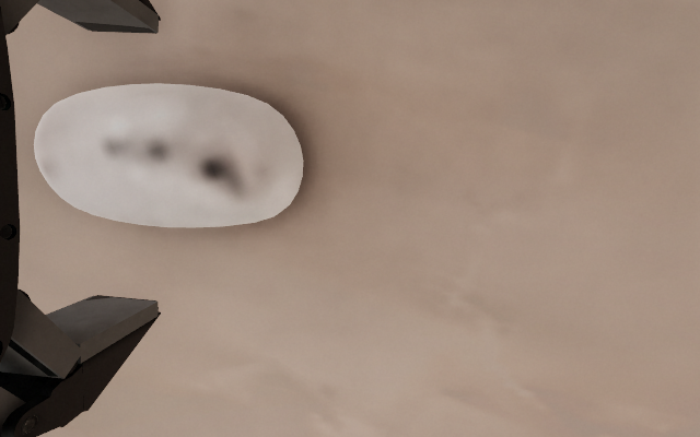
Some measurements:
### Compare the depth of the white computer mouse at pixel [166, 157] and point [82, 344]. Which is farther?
white computer mouse at pixel [166, 157]

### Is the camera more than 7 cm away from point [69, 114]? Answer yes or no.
yes

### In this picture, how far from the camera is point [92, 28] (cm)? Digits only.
12.6

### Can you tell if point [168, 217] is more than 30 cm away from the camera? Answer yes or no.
no

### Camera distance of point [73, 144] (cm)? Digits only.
13.7

